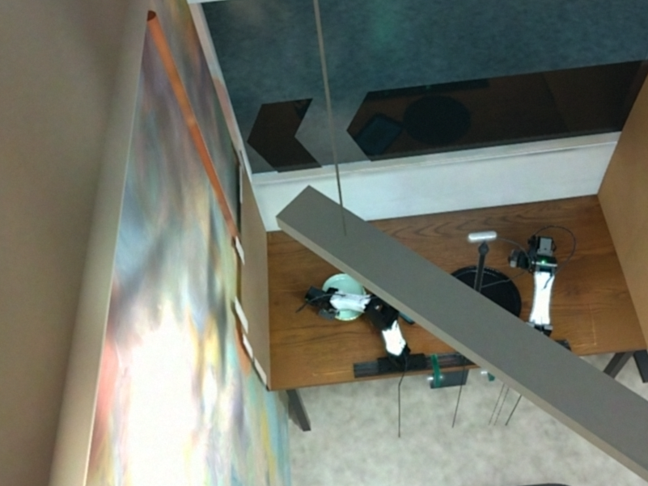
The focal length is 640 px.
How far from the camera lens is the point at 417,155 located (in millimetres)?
2784

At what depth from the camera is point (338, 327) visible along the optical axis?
2800 mm

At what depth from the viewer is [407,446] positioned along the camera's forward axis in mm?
3217

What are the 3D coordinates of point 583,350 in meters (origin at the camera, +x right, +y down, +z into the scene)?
(1.084, 0.449, 2.629)

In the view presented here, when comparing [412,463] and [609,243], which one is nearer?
[609,243]

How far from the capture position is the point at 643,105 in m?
2.474

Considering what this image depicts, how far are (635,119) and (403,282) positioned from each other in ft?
6.802

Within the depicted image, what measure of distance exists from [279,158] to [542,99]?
3.656 feet

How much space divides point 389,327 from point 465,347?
149.1cm

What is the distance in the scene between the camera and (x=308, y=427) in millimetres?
3259

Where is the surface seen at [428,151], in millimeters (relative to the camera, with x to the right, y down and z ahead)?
(456, -399, 2767)

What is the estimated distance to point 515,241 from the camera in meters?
2.950

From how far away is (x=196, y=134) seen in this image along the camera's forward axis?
189.9 cm

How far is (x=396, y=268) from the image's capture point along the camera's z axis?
0.938m

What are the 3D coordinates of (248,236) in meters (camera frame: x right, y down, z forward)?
(-0.302, -0.026, 2.581)

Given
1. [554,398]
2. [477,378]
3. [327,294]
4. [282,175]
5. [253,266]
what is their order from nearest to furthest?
1. [554,398]
2. [327,294]
3. [253,266]
4. [282,175]
5. [477,378]

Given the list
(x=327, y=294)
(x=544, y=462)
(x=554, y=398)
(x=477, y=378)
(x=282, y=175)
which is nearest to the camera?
(x=554, y=398)

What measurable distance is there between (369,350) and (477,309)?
1.875 m

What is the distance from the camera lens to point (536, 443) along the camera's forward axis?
315.9cm

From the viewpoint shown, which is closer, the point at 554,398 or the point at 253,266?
the point at 554,398

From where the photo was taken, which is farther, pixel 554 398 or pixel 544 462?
pixel 544 462

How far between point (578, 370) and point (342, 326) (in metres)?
2.002

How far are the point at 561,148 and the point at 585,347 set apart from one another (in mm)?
862
